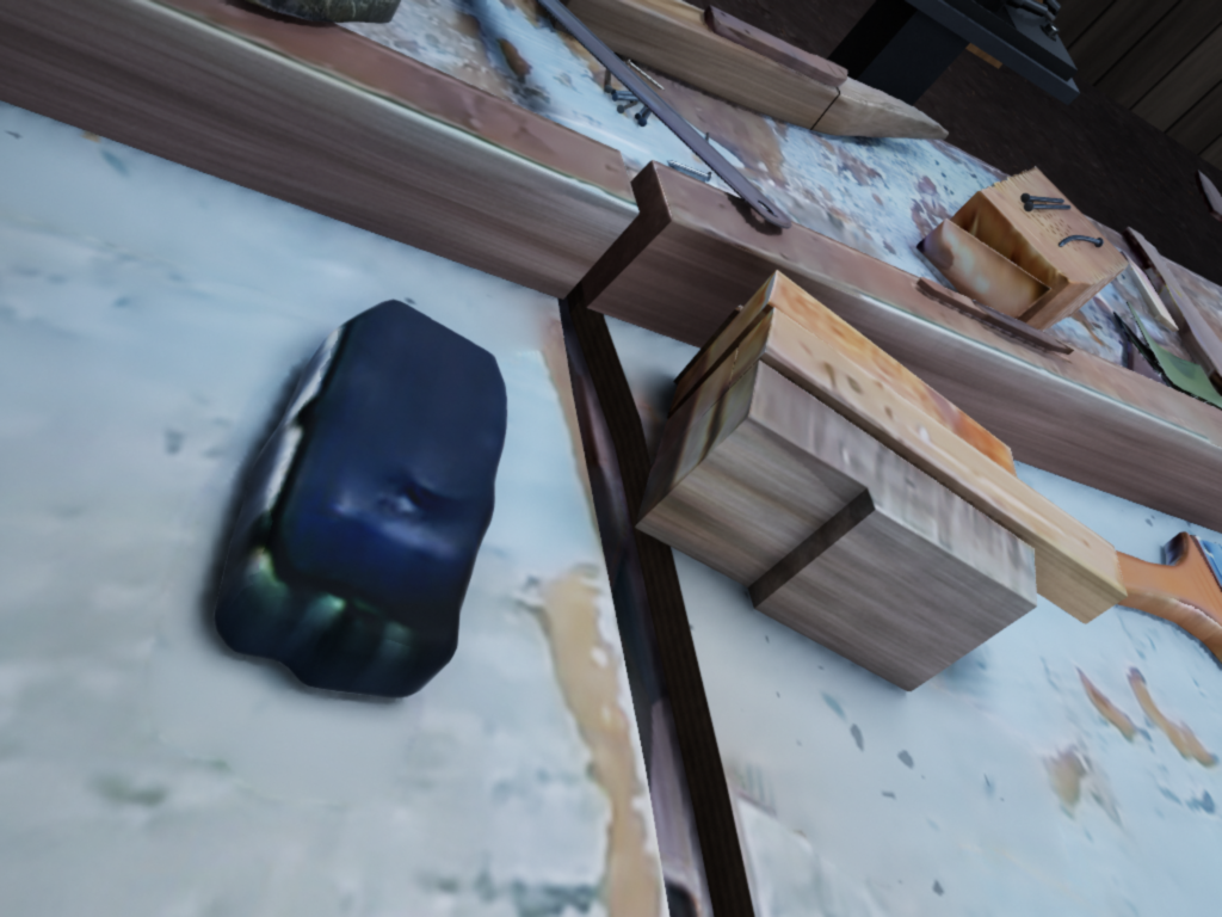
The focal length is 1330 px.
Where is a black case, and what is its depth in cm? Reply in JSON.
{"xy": [343, 539], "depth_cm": 30.8}
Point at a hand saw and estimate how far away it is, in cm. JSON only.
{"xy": [565, 18], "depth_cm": 52.1}
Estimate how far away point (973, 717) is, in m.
0.447
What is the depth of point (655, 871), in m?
0.330
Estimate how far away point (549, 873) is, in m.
0.312
